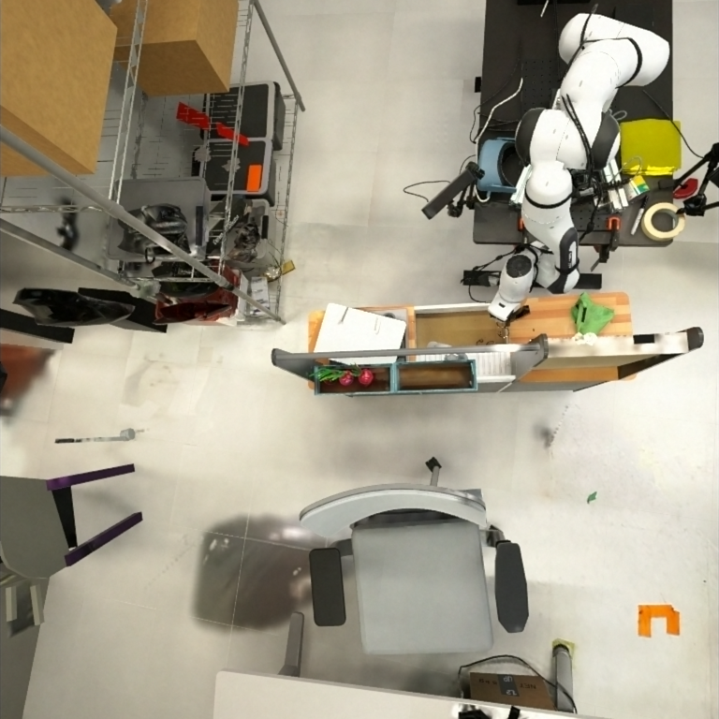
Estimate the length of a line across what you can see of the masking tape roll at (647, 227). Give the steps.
Actual size: about 11.4 cm
Opposite edges: (649, 208), (676, 235)
Size in the image = sqrt((676 - 649)^2 + (235 - 208)^2) = 38 px
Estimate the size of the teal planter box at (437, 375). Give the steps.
Actual size: about 26.2 cm
Opposite edges: (393, 378), (476, 374)
Size in the image = sqrt((476 - 393)^2 + (378 - 374)^2) = 83 px
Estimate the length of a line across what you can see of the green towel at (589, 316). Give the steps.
Actual size: about 11.8 cm
Opposite edges: (573, 306), (604, 326)
Size in the image = sqrt((604 - 573)^2 + (326 - 306)^2) = 37 px
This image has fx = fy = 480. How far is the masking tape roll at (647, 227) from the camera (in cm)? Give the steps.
Depth = focal length * actual size / size in the image = 480 * 11.4 / 38 = 144.0 cm
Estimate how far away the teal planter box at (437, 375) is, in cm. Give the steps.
Depth = focal length * actual size / size in the image = 480 * 26.2 / 83 = 151.5 cm
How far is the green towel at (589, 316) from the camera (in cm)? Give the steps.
Depth = focal length * actual size / size in the image = 480 * 11.8 / 37 = 153.1 cm
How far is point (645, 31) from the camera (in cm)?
112.5
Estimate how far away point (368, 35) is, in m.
2.587
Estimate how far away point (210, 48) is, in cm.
168.9
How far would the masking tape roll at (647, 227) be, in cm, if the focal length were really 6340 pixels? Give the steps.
Depth = focal length * actual size / size in the image = 6340 * 11.4 / 38 = 1902.0 cm
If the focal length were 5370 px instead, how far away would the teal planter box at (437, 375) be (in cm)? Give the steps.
Depth = focal length * actual size / size in the image = 5370 * 26.2 / 83 = 1695.1 cm
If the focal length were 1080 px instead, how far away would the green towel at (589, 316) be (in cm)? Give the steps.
Depth = focal length * actual size / size in the image = 1080 * 11.8 / 37 = 344.4 cm
